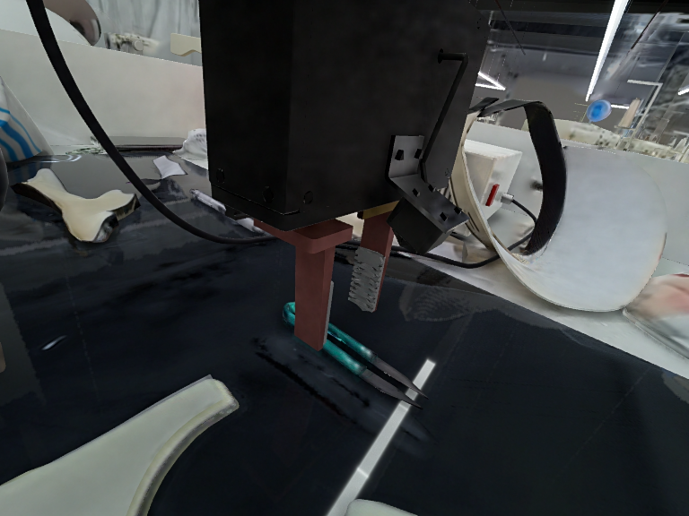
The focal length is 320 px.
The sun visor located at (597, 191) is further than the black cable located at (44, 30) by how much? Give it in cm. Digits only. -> 28.4
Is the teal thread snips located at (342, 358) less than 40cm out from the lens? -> yes
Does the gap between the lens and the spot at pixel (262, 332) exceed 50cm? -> no
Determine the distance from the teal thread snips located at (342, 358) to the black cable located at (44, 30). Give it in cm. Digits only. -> 21.7
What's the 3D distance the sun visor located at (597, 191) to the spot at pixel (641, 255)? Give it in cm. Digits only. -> 10.3
